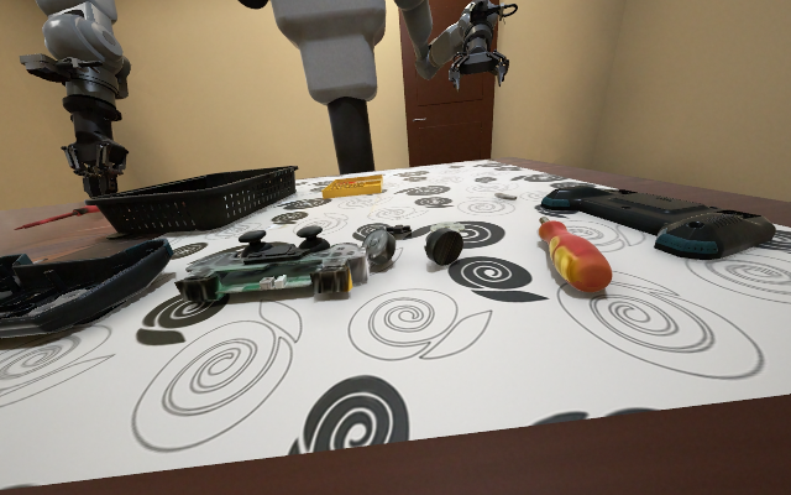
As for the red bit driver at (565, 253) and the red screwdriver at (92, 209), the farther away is the red screwdriver.
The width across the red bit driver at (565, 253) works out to 2.4 cm.
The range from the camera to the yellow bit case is 44.7 cm.
